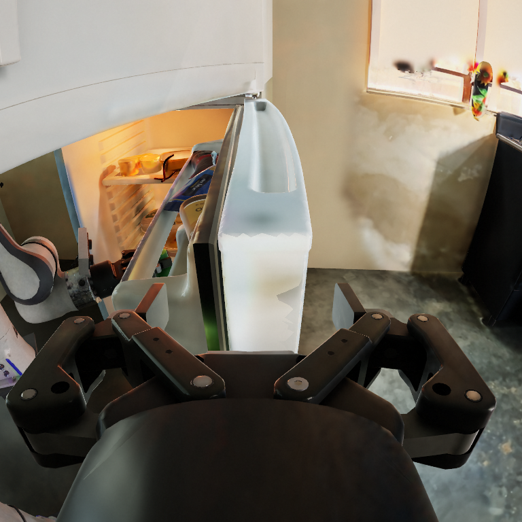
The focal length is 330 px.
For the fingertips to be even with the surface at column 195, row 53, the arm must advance 29.1 cm.
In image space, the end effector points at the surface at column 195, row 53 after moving up.
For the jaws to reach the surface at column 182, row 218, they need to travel 8.3 cm to the left, 0.2 cm up and 21.6 cm forward.
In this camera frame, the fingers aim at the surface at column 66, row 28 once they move up.
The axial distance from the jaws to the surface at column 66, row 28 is 10.4 cm.
